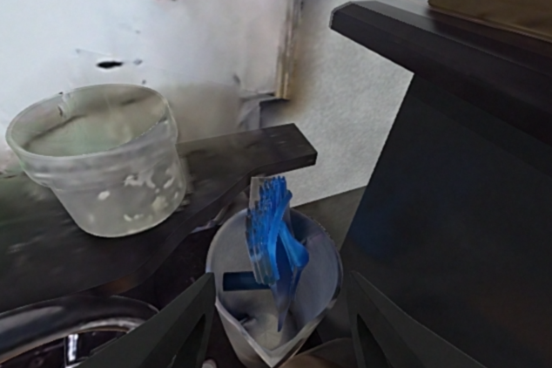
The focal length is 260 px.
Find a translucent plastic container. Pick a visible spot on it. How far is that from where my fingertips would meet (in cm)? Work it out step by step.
Where the fingertips would meet: pixel (280, 285), depth ≈ 10.8 cm
Translucent plastic container: pixel (112, 151), depth ≈ 14.0 cm
Ahead = object depth - fingertip depth = 14.0 - 10.8 = 3.2 cm
Right of the fingertips ≈ -8.9 cm
Down from the fingertips ≈ -5.6 cm
Straight-line distance = sqrt(ahead^2 + right^2 + down^2) = sqrt(3.2^2 + (-8.9)^2 + (-5.6)^2) = 11.0 cm
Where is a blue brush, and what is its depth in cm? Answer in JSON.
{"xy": [264, 235], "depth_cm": 11.6}
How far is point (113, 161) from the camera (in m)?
0.144
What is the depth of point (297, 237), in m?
0.227
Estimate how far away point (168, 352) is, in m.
0.067
